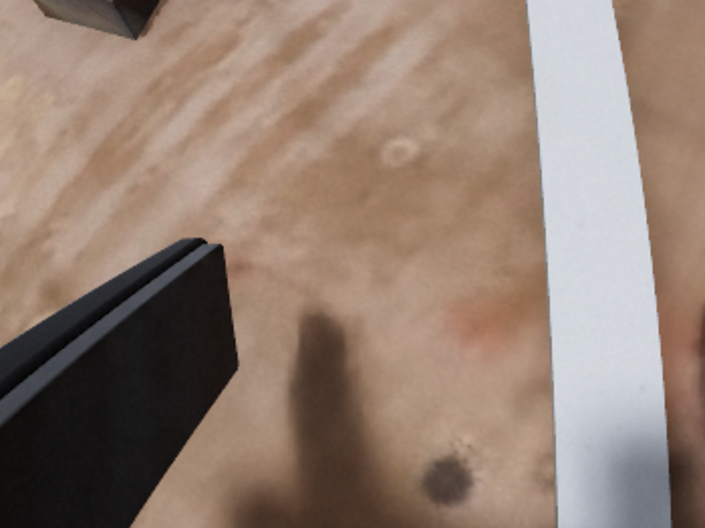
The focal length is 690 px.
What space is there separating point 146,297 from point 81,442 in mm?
21

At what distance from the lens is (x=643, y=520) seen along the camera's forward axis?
10.8 cm

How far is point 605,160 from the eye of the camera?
137mm

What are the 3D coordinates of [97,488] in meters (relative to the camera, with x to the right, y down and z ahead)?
(-0.025, 0.021, 0.062)

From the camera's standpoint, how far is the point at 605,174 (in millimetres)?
136

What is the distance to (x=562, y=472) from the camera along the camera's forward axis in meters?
0.115

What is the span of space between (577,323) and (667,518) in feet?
0.133

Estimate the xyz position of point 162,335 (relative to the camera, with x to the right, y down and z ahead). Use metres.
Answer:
(-0.023, 0.008, 0.079)

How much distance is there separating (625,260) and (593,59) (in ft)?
0.168

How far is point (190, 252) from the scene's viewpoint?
9.7 cm

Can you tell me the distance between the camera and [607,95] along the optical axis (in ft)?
0.471

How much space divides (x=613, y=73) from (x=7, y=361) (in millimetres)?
136

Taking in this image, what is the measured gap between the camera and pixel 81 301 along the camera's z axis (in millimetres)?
75

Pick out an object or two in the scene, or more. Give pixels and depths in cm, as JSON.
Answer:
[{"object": "narrow white offcut strip", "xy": [609, 230], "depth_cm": 13.1}]

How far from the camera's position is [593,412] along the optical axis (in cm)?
11.8
